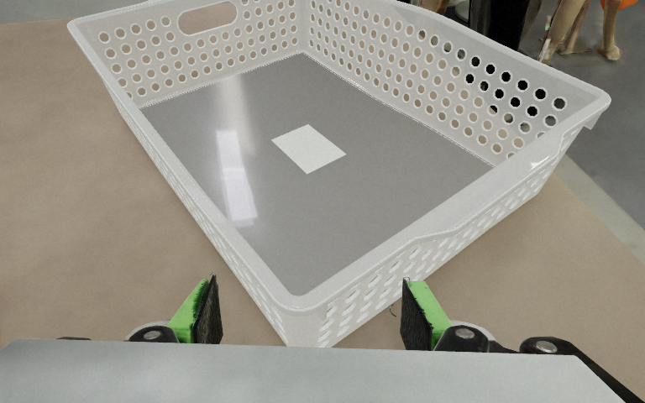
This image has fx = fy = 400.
What is the depth value of the shop dummy @ (563, 15)?
a: 6.00 m b: 1.67 m c: 3.16 m
b

Is the separation between the spot at (28, 38) and the camera under 0.2 m?
a: No b: Yes
a

Camera-to-spot at (176, 50) range?
a: 0.20 m b: 0.42 m
b

Give an estimate of the distance between the spot at (28, 38) and the shop dummy @ (563, 15).
a: 1.89 m b: 1.32 m
a

Less than 0.39 m between the lens and the white plastic basket @ (310, 190)?
a: No b: Yes
b

please estimate depth for the spot at (573, 201)
a: 0.27 m b: 0.13 m
a

